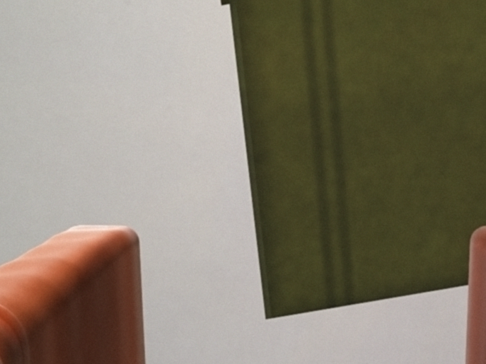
gripper line to pixel (x=288, y=331), vertical (wrist cam) ... 19 centimeters down
pixel (x=288, y=331) along-axis offset from fingertips ... 38 centimeters
required lateral move for pixel (x=288, y=331) ... left
